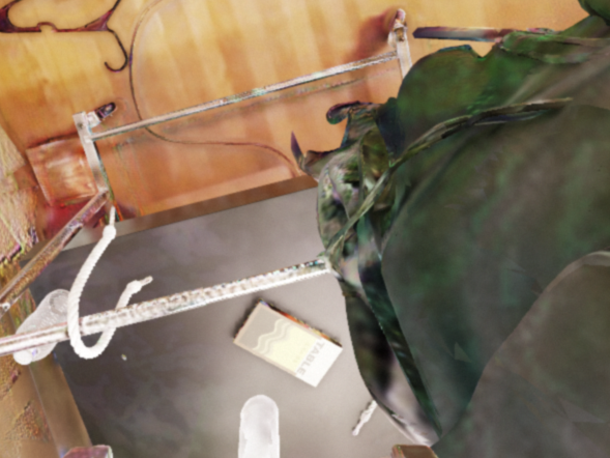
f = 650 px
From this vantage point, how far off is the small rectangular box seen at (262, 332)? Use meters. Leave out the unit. 1.17
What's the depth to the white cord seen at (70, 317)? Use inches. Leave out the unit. 28
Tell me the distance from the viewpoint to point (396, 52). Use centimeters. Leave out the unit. 137
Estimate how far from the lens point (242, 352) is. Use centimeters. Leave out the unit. 120
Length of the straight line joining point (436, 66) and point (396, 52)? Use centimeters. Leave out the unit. 53
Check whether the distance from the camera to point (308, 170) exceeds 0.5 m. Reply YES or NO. YES.
